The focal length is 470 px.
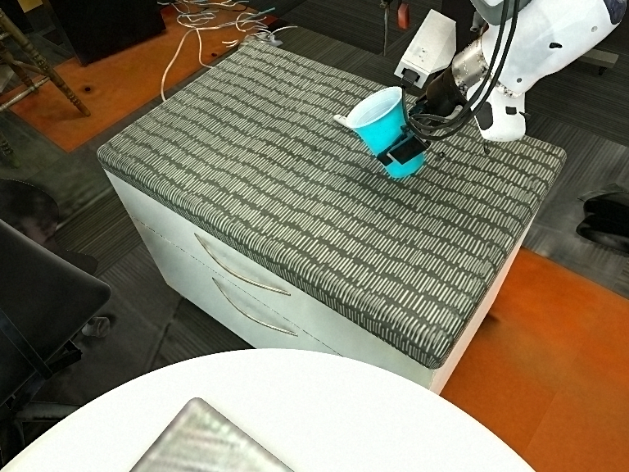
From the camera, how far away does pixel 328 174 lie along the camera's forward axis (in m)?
0.82

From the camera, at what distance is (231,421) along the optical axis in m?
0.43

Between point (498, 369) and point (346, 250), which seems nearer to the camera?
point (346, 250)

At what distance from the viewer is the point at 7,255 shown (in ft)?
2.80

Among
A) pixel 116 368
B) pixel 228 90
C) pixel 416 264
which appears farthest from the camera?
pixel 116 368

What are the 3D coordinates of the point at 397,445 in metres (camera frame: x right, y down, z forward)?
(0.072, 0.182, 0.407)

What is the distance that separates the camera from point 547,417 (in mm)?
1106

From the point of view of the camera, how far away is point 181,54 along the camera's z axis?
221.6 centimetres

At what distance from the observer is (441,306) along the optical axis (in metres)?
0.65

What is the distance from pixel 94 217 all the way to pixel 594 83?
1.97 metres

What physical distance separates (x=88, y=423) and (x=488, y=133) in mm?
533

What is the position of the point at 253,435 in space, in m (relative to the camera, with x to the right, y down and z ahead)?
(-0.055, 0.180, 0.422)

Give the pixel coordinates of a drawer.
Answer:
(242, 315)

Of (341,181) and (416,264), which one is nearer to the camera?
(416,264)

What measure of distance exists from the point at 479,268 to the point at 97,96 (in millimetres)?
1937

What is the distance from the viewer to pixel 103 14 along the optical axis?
6.971 feet

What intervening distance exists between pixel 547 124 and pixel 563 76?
32.8cm

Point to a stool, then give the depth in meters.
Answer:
(18,37), 1.659 meters

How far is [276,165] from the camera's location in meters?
0.85
